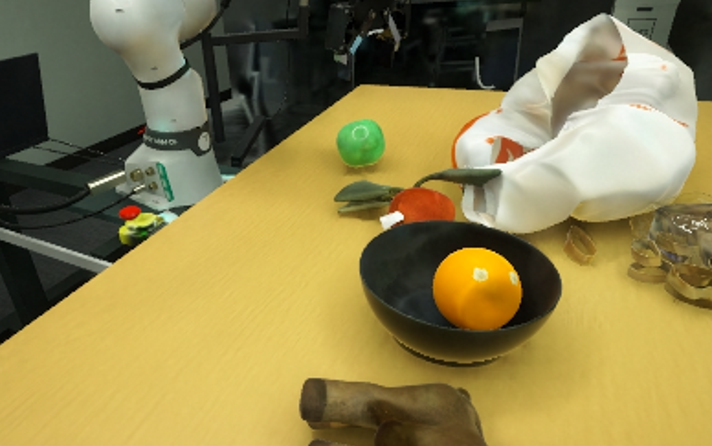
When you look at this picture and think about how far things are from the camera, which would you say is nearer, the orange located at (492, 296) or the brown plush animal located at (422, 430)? The brown plush animal.
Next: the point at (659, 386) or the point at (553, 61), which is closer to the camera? The point at (659, 386).
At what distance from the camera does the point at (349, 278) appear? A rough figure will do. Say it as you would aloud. Twenty-two inches.
